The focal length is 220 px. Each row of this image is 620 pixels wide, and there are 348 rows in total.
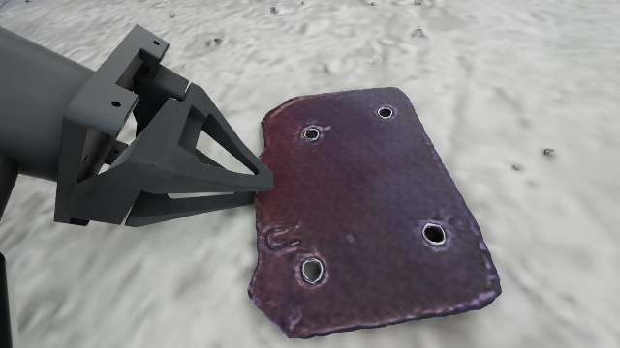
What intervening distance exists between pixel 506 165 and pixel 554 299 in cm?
9.6

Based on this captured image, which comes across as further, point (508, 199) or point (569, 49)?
point (569, 49)

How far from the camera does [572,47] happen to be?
0.251 metres

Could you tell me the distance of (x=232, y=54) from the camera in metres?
0.310

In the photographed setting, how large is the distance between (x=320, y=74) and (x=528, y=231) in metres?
0.242

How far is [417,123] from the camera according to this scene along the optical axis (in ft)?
0.645

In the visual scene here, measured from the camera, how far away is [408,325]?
0.413 feet

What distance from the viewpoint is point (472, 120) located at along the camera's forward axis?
0.205 m

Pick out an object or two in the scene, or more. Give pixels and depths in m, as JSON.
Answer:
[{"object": "dark maroon metal plate", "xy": [363, 240], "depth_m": 0.145}]

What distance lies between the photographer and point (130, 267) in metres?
0.158

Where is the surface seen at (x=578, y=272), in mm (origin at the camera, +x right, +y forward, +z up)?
(165, 133, -60)

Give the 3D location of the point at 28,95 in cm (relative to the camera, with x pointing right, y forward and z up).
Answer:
(-10.4, 8.0, 2.9)

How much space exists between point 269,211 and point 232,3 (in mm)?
450

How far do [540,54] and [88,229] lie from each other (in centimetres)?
48.9

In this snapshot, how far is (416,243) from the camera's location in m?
0.141

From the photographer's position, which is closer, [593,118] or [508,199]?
[508,199]

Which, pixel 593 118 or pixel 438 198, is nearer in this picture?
pixel 438 198

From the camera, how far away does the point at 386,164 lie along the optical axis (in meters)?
0.175
